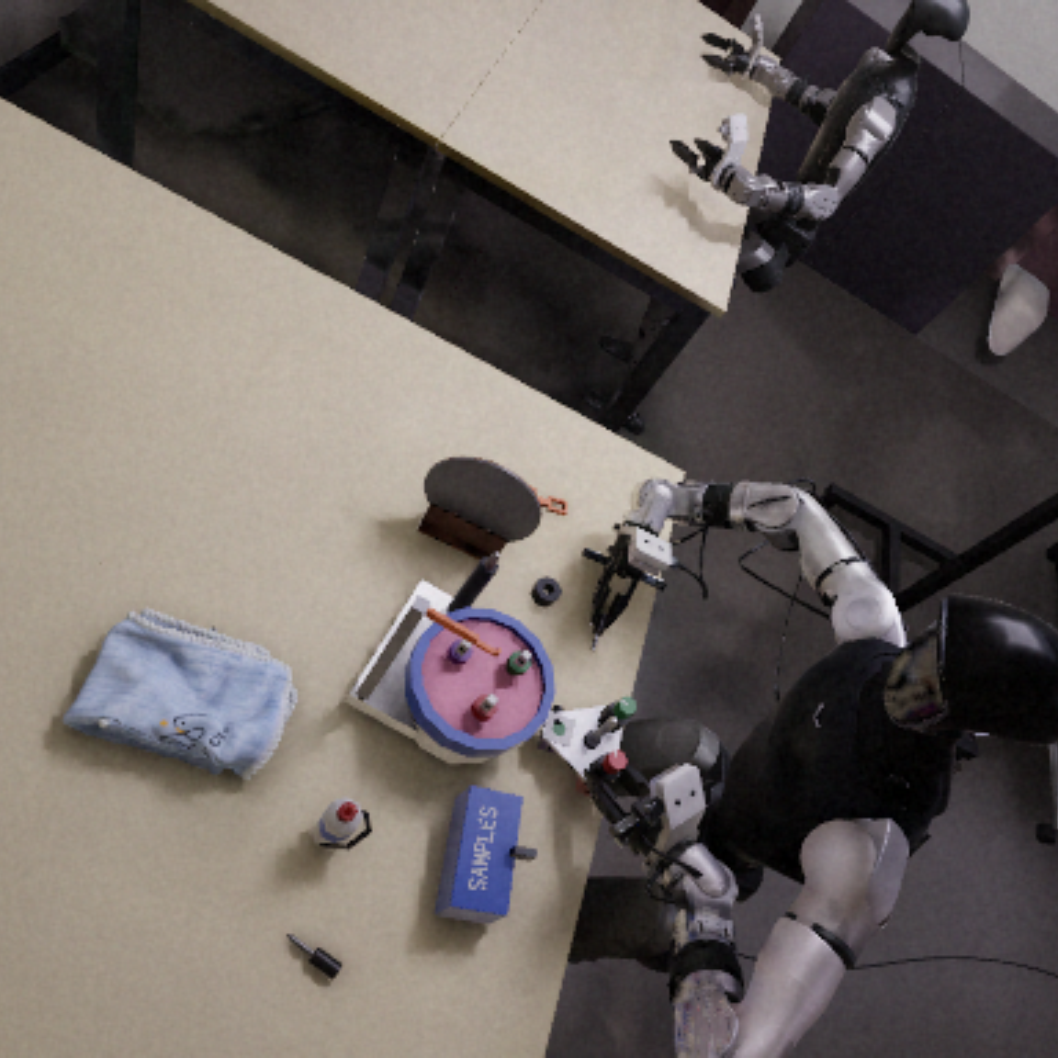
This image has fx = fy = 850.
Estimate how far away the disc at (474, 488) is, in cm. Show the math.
Physical span ≈ 14.0 cm
Edge pixels: (433, 467), (539, 521)
Span in the image = √((539 − 433)² + (521 − 467)²) = 119 px
Depth = focal length × physical span ÷ span in the image = 850 × 14.0 ÷ 119 = 100.0 cm
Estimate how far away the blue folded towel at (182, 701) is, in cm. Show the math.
Physical span ≈ 12.4 cm
Edge pixels: (165, 757), (205, 628)
Span in the image = √((205 − 165)² + (757 − 628)²) = 135 px
Depth = focal length × physical span ÷ span in the image = 850 × 12.4 ÷ 135 = 78.1 cm
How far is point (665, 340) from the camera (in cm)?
171.3
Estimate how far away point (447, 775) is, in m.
0.919
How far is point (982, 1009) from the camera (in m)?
2.023
